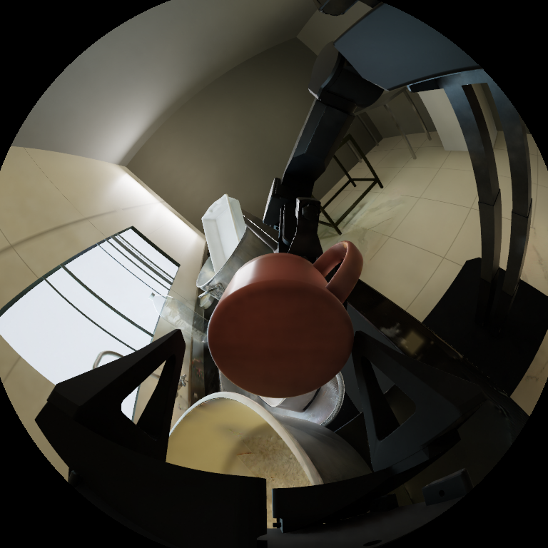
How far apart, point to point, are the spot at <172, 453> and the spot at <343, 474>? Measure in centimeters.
I'd say 34.7 cm.
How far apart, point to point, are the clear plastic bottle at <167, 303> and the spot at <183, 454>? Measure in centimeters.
I'd say 58.8 cm.
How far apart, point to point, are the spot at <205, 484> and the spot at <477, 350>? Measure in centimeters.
I'd say 103.9 cm.
